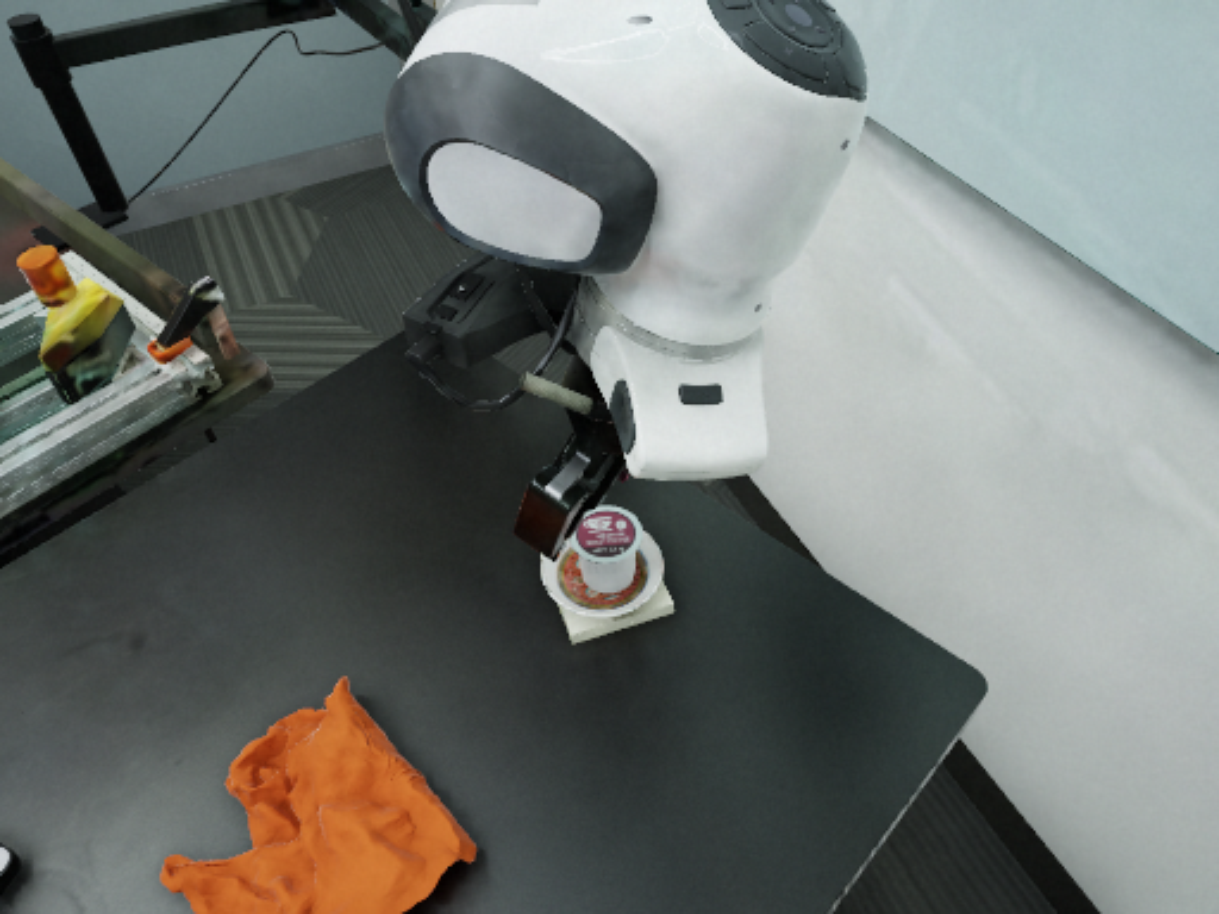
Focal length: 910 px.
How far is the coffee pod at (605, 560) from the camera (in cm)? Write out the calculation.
Actual size ~ 5.9 cm
Edge pixels: (605, 507), (605, 592)
Size in pixels = 592 - 507 = 85 px
Distance = focal length * actual size / size in pixels = 910 * 5.9 / 85 = 63.2 cm
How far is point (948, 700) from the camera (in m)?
0.598
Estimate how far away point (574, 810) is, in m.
0.555
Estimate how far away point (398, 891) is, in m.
0.494
